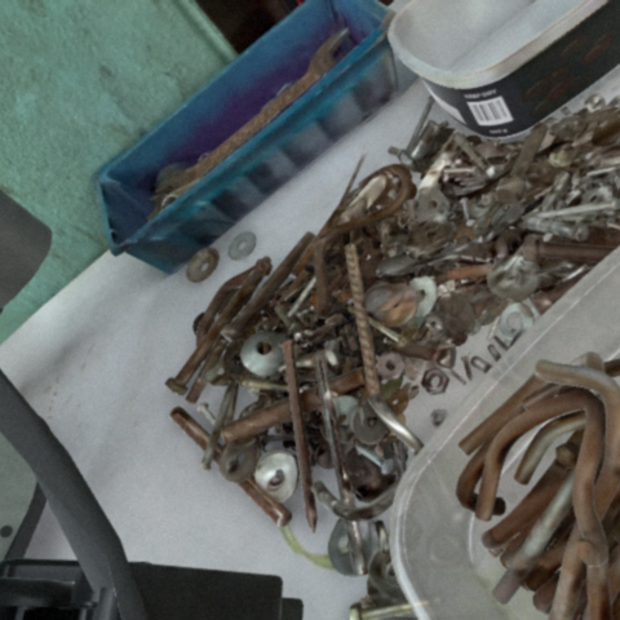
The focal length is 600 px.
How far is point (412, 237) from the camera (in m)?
0.397
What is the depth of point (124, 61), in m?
0.502
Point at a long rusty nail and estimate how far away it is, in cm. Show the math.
Pixel: (304, 454)
Endpoints: (287, 339), (310, 529)
Size in pixels = √((310 - 287)² + (529 - 339)²) = 191 px
Actual size ≈ 11.2 cm
Distance = focal length × actual size / size in pixels = 600 × 11.2 / 191 = 35.2 cm
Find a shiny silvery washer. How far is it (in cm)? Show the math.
Pixel: (275, 490)
Endpoints: (277, 449), (277, 502)
Size in pixels = 502 - 449 = 53 px
Actual size ≈ 3.1 cm
Distance = focal length × actual size / size in pixels = 600 × 3.1 / 53 = 35.1 cm
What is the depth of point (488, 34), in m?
0.469
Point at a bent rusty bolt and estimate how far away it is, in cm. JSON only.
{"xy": [584, 460], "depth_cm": 21.1}
